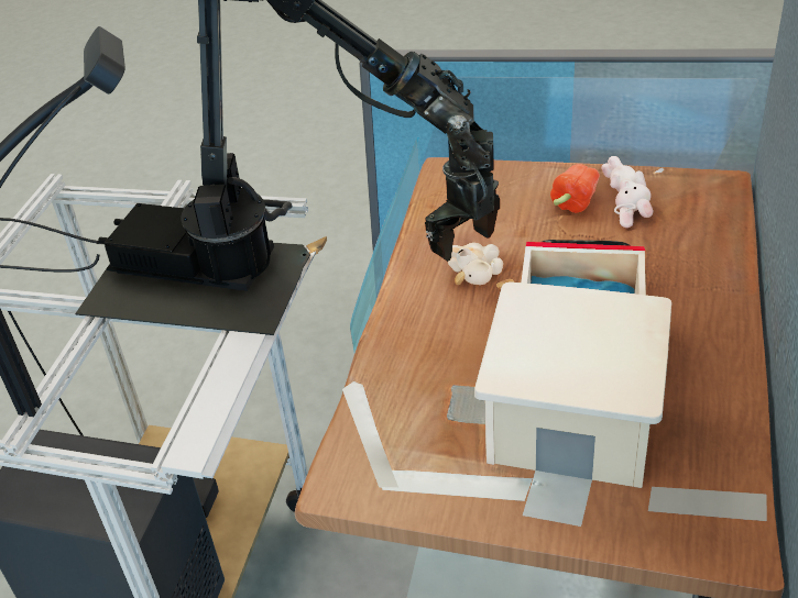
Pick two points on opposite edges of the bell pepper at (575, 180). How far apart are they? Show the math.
Physical size ≈ 6.2 cm
Edge pixels: (566, 209), (581, 163)
Apparent size = √((581 - 566)² + (209 - 163)²) = 48 px
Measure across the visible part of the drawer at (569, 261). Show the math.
Physical size ≈ 11.5 cm
Edge pixels: (523, 257), (644, 269)
Apparent size = √((644 - 523)² + (269 - 257)²) = 122 px
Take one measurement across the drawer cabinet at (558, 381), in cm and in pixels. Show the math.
Physical size ≈ 15.1 cm
Edge pixels: (478, 372), (664, 394)
Apparent size = √((664 - 478)² + (394 - 372)²) = 187 px
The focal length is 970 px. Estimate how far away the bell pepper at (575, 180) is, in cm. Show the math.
Distance from the camera = focal length · physical size / apparent size = 970 · 6.2 / 48 = 125.3 cm
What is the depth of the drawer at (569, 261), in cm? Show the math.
Distance from the camera = focal length · physical size / apparent size = 970 · 11.5 / 122 = 91.4 cm
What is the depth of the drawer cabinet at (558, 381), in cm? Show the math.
Distance from the camera = focal length · physical size / apparent size = 970 · 15.1 / 187 = 78.3 cm
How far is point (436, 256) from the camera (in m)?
1.145
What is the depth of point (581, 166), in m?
1.173
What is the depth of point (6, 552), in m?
1.309
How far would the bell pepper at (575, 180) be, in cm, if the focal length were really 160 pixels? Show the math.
Distance from the camera = focal length · physical size / apparent size = 160 · 6.2 / 48 = 20.7 cm
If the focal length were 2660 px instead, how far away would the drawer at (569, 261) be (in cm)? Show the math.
Distance from the camera = focal length · physical size / apparent size = 2660 · 11.5 / 122 = 250.7 cm
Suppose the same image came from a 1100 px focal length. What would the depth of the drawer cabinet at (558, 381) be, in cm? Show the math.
Distance from the camera = focal length · physical size / apparent size = 1100 · 15.1 / 187 = 88.8 cm
